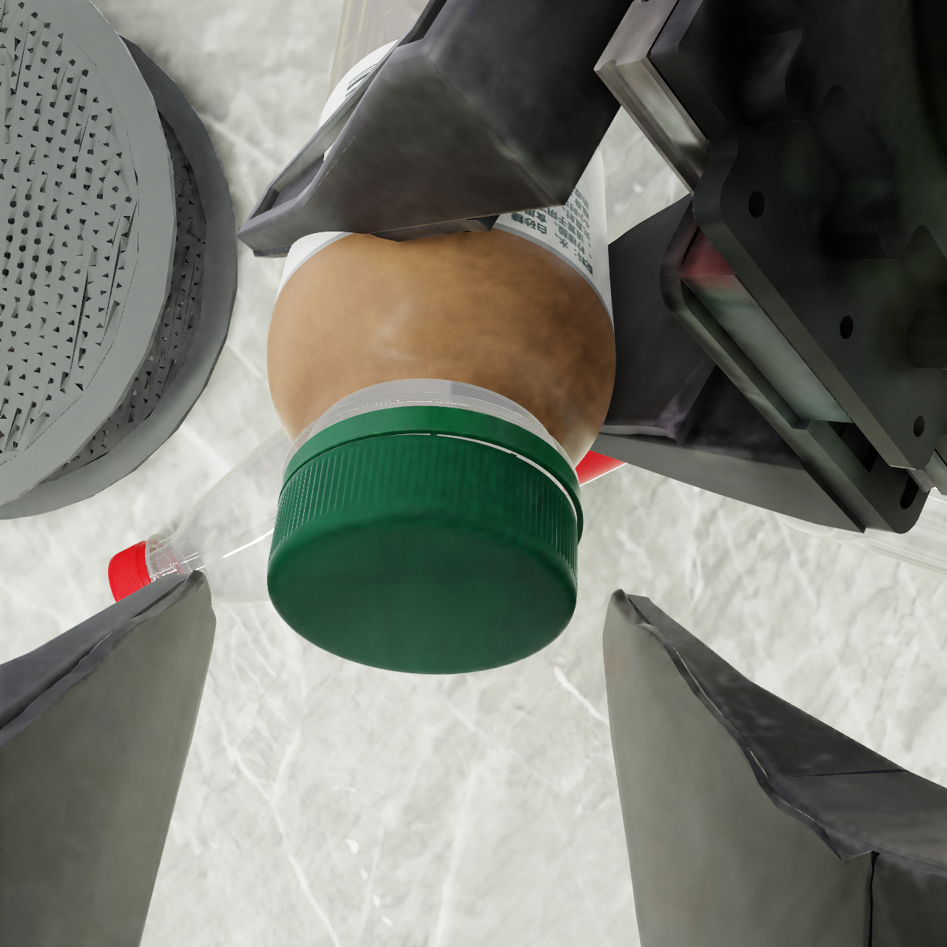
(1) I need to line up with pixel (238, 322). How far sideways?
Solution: I'd say 85 mm left.
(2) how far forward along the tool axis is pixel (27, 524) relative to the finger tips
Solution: 162 mm forward.
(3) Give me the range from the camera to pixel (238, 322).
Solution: 394 mm from the camera.
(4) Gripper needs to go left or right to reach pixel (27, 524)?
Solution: Confirmed: left.
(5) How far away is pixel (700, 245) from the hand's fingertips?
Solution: Distance is 58 mm.
